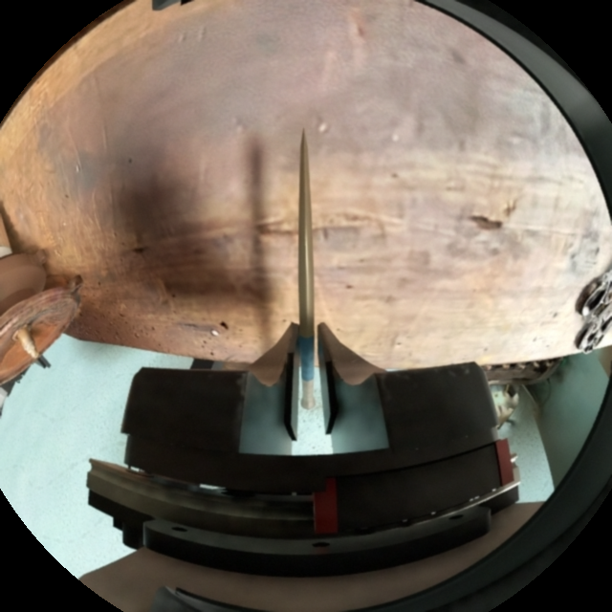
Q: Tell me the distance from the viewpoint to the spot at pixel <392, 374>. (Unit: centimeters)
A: 3.3 cm from the camera.
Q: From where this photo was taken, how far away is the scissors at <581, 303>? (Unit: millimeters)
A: Roughly 147 mm from the viewpoint.
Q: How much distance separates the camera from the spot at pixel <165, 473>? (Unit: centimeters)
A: Around 2.4 cm.
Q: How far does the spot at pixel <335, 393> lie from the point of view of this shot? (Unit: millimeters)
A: About 81 mm from the camera.
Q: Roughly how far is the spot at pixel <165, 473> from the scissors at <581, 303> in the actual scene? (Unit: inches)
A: Around 13.8 in, point to point.
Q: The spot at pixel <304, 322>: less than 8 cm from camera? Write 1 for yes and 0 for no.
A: 0
